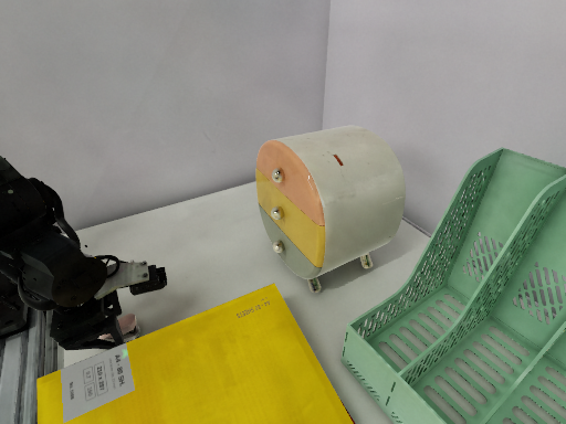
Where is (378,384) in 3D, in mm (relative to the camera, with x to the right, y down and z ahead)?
(120, 217, 395)

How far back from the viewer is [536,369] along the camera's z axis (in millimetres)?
447

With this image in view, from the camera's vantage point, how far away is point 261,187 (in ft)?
1.96

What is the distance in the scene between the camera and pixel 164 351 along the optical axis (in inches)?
15.97

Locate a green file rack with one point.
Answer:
(528,198)

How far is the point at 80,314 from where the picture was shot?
408 millimetres

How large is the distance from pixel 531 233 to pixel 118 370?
21.15 inches

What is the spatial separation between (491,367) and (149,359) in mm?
472

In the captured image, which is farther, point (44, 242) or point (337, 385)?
point (337, 385)

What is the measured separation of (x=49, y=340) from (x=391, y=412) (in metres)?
0.52

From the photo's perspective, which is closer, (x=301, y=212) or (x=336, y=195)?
(x=336, y=195)

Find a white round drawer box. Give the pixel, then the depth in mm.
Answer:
(328, 194), 441 mm

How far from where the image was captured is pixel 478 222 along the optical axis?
0.48 m

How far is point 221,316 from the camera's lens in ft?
1.46

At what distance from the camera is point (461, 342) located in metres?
0.48

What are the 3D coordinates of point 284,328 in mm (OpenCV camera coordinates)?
(2, 164, 442)

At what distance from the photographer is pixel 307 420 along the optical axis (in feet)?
1.21

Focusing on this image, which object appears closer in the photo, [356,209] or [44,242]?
[44,242]

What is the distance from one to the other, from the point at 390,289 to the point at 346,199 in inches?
8.90
